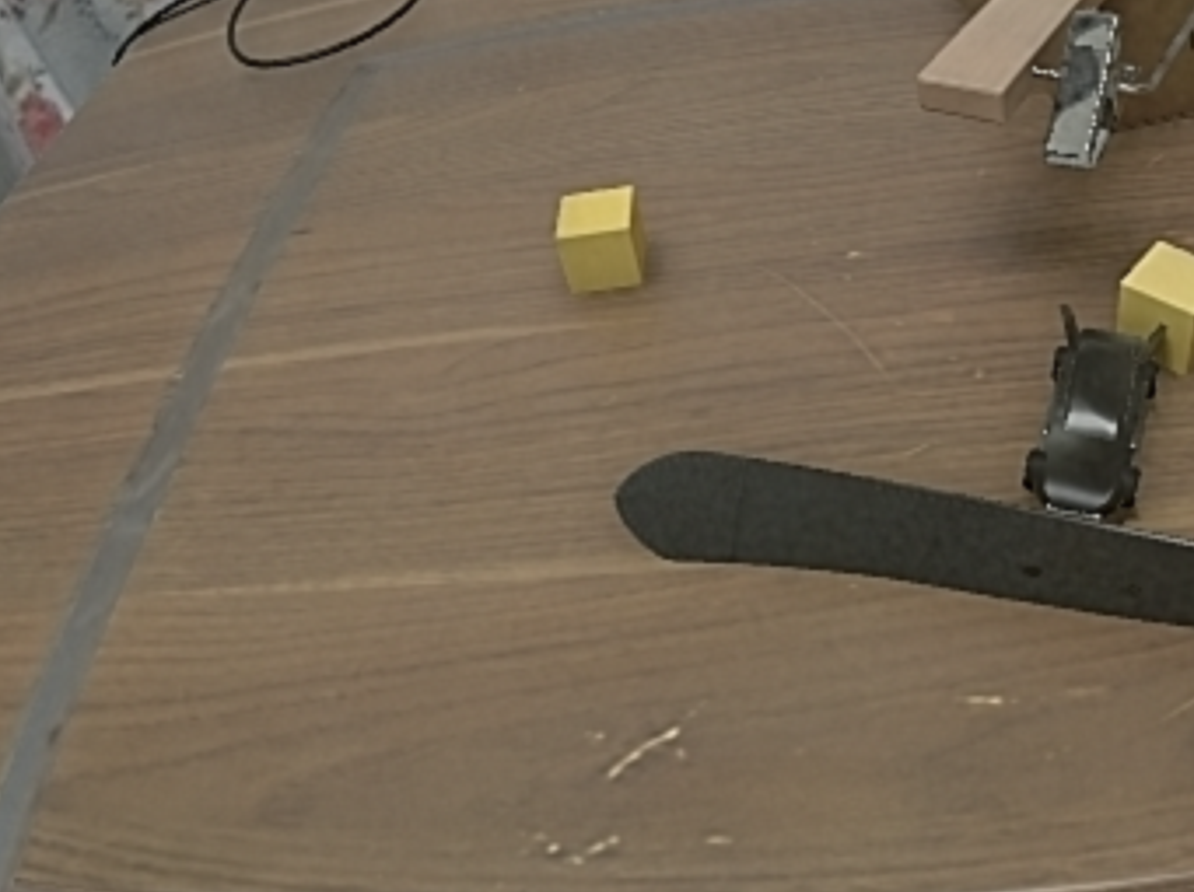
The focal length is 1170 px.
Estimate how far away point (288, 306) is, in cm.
43.1
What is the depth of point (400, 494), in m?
0.35
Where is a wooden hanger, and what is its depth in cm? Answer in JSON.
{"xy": [1038, 22], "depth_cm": 33.7}
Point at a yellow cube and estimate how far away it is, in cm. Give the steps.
Position in the image: (597, 253)
Edge pixels: (595, 193), (608, 290)
Apparent span = √((608 − 595)² + (290 − 193)²) = 98 px
Physical span ≈ 3.5 cm
Distance = focal length × physical span / apparent span = 1170 × 3.5 / 98 = 41.8 cm
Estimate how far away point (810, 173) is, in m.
0.44
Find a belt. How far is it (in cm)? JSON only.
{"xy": [817, 501], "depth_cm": 30.6}
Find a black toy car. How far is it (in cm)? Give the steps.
Position in the image: (1083, 428)
Edge pixels: (1047, 407), (1144, 425)
Apparent span = √((1144 − 1047)² + (425 − 407)²) = 99 px
Physical span ≈ 2.8 cm
Distance = focal length × physical span / apparent span = 1170 × 2.8 / 99 = 33.1 cm
